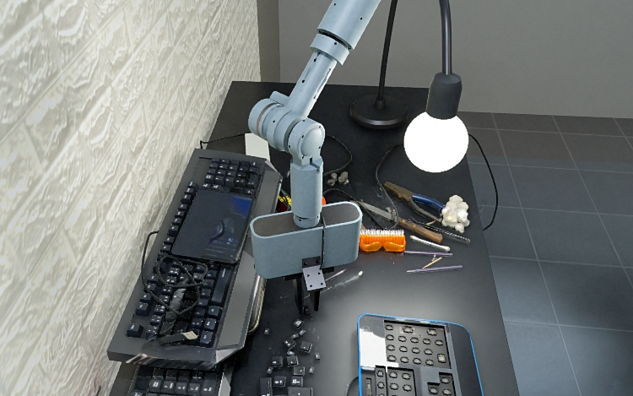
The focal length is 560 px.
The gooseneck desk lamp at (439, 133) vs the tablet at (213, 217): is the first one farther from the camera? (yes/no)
No
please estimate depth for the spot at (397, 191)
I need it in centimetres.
114.9
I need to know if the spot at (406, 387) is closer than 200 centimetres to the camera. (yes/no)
Yes
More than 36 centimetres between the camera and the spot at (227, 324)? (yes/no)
Yes
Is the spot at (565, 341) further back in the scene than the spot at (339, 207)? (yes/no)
Yes
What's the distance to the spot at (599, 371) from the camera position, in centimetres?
177.4
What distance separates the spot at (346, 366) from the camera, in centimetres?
83.7
